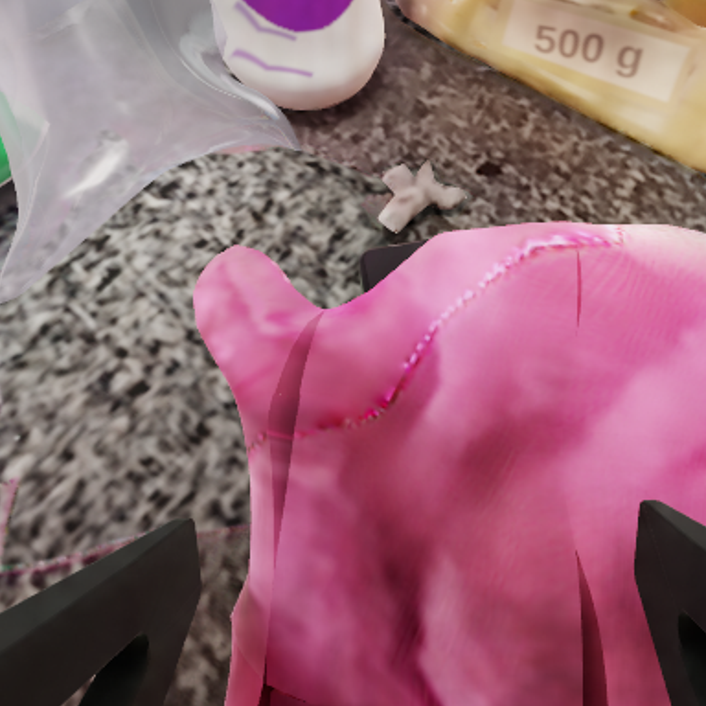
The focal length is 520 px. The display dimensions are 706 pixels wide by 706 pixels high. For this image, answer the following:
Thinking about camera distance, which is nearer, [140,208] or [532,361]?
[532,361]

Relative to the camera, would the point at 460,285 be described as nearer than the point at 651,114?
Yes

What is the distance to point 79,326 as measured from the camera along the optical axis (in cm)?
27.2

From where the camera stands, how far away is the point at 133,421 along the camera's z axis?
0.257 metres

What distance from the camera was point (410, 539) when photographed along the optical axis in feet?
0.348

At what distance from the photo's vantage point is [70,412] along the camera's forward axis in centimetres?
26.0

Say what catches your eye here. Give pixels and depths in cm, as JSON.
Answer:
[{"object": "clear plastic bag", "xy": [135, 89], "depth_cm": 22.1}]

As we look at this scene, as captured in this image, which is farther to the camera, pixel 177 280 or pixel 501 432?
pixel 177 280

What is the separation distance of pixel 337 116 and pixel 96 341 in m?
0.178

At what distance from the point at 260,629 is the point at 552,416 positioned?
67 millimetres

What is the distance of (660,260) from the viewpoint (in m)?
0.102

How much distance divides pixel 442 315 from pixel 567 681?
63 mm

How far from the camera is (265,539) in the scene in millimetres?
113

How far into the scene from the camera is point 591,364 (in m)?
0.102

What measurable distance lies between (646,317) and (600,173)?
231 mm

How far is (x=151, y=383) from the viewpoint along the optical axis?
0.858ft

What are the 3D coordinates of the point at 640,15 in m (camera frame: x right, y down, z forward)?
(0.177, -0.208, 0.260)

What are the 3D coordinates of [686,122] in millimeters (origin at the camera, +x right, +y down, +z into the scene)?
(208, -144, 271)
